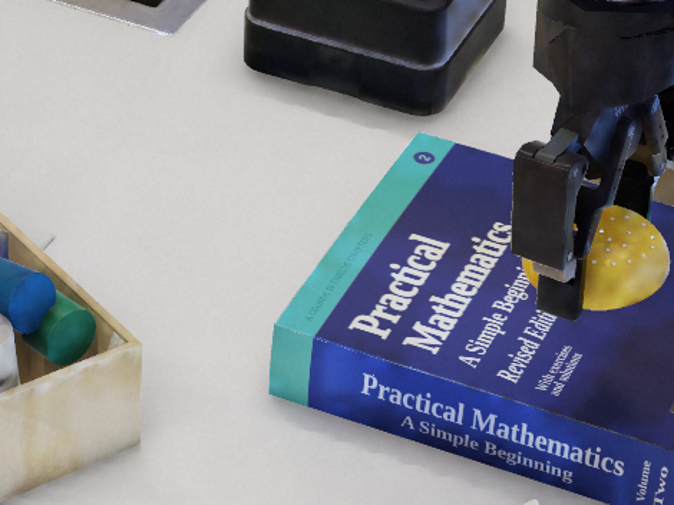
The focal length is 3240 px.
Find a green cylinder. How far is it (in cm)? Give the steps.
Position in the image: (73, 323)
Edge pixels: (44, 357), (78, 305)
Size in pixels = √((78 − 44)² + (357 − 305)²) = 62 px
Actual size ≈ 2.9 cm
Distance from the camera = focal length × actual size / size in pixels = 3240 × 2.9 / 62 = 151.5 cm
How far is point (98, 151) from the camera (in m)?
1.781
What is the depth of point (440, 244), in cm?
165.3
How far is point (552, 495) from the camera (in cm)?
157.5
